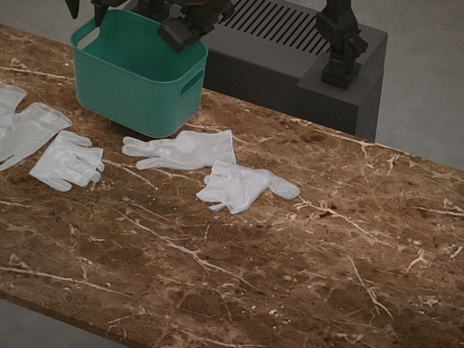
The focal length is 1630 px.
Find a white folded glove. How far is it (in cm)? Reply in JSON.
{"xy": [227, 178], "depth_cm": 309.4}
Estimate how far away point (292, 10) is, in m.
3.730
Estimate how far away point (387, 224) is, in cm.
303.1
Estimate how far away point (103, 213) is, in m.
3.016
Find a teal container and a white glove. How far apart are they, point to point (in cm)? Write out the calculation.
Teal container: pixel (128, 68), depth ~ 326.7 cm
White glove: pixel (50, 166), depth ~ 309.8 cm
Offset in the image plane ~ 24.0 cm
Depth offset = 326.7 - 309.8 = 16.9 cm
Straight-line distance = sqrt(offset in the image plane**2 + depth offset**2) = sqrt(24.0**2 + 16.9**2) = 29.4 cm
